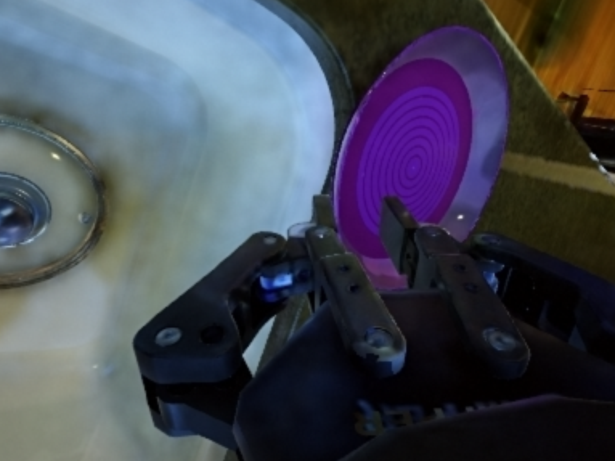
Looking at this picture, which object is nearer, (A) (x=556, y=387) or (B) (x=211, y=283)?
(A) (x=556, y=387)

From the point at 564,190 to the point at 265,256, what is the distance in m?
0.53

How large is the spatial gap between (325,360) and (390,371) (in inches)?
0.58

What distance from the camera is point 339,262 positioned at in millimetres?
100

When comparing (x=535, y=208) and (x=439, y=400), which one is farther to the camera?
(x=535, y=208)

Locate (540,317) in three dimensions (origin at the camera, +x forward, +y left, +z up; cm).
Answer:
(11.2, -7.4, -2.7)

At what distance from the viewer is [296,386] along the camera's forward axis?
2.85 inches

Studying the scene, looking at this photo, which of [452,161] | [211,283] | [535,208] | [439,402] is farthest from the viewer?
[535,208]

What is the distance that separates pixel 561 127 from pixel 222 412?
0.48 metres

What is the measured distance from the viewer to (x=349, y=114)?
217 mm

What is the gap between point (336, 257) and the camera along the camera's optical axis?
0.10m

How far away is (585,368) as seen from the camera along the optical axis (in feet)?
0.25

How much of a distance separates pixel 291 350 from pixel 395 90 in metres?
0.19

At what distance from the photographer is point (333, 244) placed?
11.7 cm

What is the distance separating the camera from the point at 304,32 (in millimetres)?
187

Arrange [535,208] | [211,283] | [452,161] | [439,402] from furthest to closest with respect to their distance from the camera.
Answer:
[535,208]
[452,161]
[211,283]
[439,402]

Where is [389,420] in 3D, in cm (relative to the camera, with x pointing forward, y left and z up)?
(6.6, -1.5, -3.5)

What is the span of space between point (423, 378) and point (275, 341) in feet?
0.66

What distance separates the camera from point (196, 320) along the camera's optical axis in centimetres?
8.4

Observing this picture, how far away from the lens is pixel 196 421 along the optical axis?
8.0 cm

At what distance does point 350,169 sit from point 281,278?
122 millimetres

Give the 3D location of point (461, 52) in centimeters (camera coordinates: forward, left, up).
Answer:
(23.6, -10.7, 12.3)
